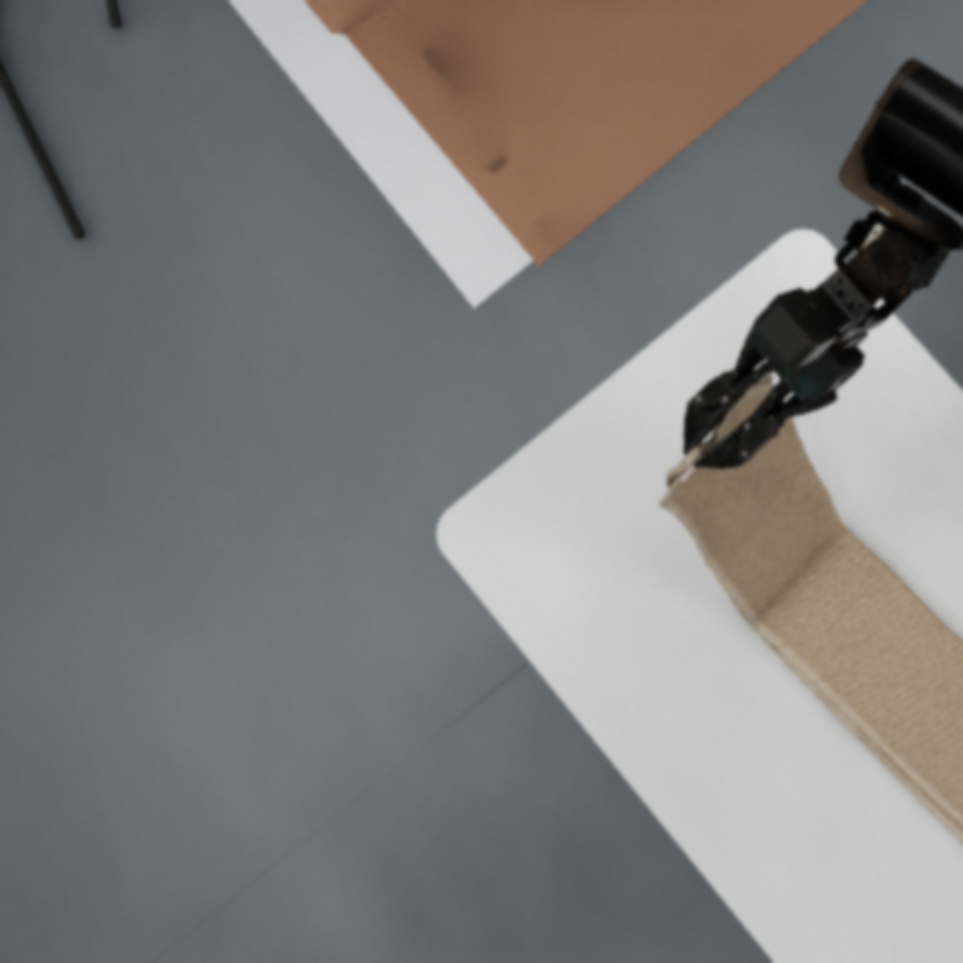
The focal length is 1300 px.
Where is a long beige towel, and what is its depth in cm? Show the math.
Location: (796, 536)
Edges: (807, 687), (918, 595)
Apparent size = √((918 - 807)² + (687 - 595)²) = 144 px
Physical size ≈ 16.6 cm
Depth = focal length · physical size / apparent size = 1300 · 16.6 / 144 = 149.9 cm
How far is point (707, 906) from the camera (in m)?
2.23
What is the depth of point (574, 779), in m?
2.27
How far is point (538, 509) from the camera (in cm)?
153.7
